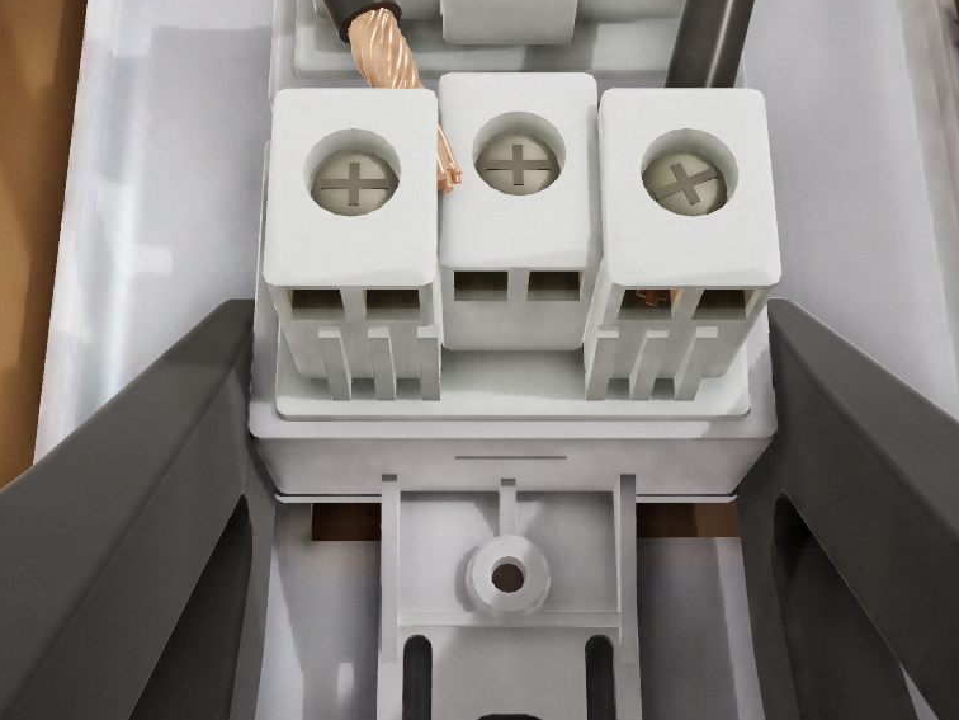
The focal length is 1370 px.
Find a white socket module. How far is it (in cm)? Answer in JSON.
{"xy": [558, 3], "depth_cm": 9.4}
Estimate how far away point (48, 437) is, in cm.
10.8
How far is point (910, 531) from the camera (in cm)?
6.7
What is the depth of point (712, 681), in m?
0.106
